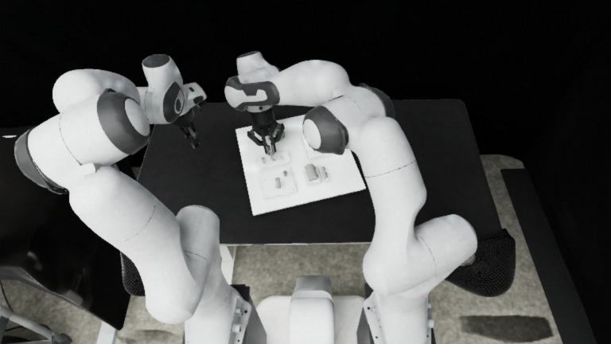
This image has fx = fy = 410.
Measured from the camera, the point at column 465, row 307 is 190 centimetres away.
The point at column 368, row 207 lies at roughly 132 centimetres from the camera.
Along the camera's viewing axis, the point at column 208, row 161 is 145 centimetres out.
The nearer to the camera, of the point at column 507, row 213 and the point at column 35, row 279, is the point at column 35, row 279.
